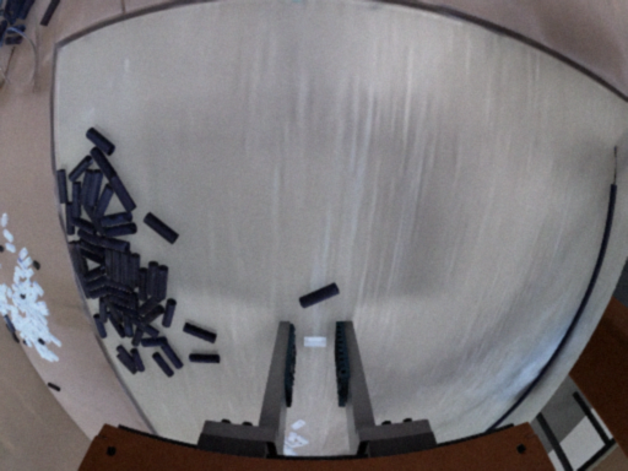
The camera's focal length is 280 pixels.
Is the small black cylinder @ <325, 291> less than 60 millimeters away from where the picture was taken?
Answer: Nope
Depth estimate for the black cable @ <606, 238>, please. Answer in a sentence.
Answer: I'd say 129 millimeters.
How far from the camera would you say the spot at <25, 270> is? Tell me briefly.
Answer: 142 millimeters from the camera.
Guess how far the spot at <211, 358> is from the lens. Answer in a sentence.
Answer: That's 161 millimeters.
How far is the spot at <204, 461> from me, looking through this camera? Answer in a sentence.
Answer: Its depth is about 64 millimeters.
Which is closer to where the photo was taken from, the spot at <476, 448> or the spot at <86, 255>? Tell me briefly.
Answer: the spot at <476, 448>
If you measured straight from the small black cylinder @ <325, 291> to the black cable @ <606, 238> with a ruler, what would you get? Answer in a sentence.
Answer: The distance is about 210 millimeters.
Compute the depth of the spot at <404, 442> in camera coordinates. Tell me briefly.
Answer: Maybe 74 millimeters.
